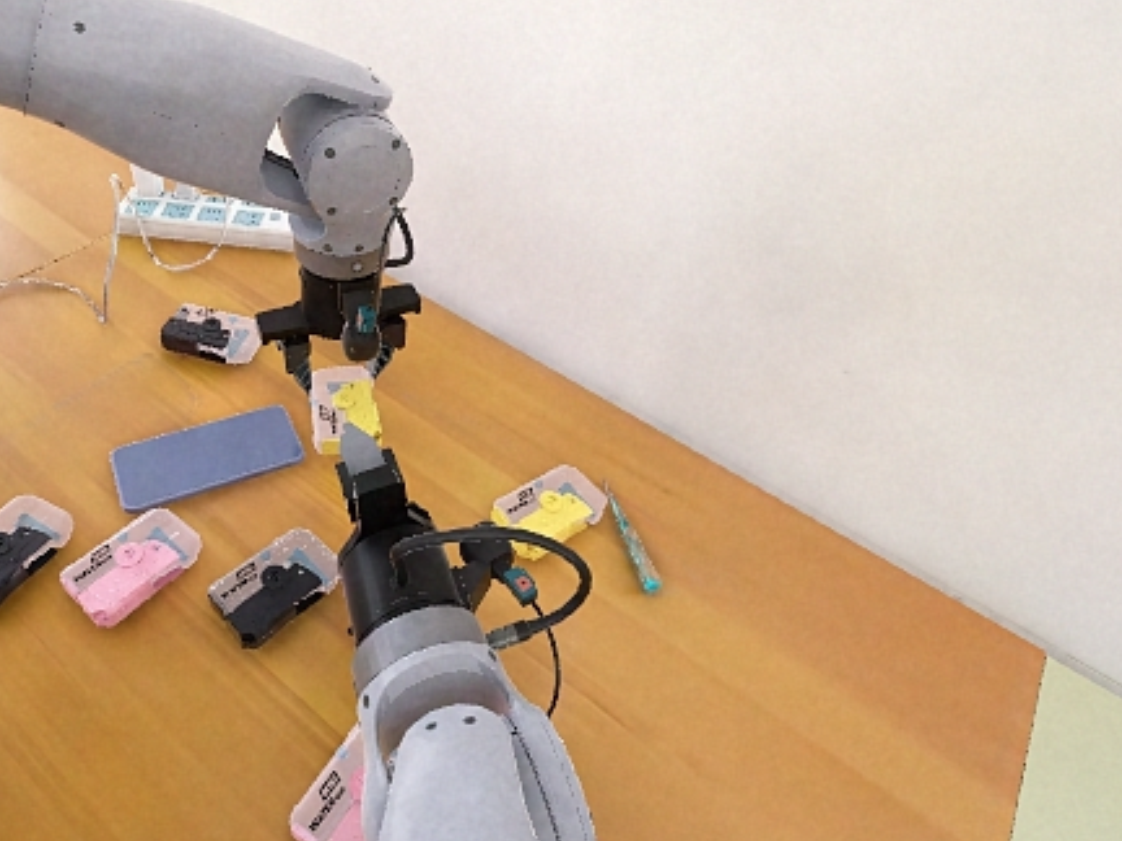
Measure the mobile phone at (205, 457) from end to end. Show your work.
Actual size ≈ 15.8 cm
Endpoints: (117, 483), (295, 432)
Size in pixels = sqrt((295 - 117)^2 + (483 - 432)^2) = 185 px
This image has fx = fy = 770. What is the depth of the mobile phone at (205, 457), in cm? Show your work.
Depth = focal length * actual size / size in pixels = 770 * 15.8 / 185 = 65.8 cm
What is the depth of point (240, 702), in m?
0.551
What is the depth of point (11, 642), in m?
0.567
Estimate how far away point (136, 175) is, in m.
0.920
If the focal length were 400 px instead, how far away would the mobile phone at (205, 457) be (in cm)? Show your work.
Depth = focal length * actual size / size in pixels = 400 * 15.8 / 185 = 34.2 cm
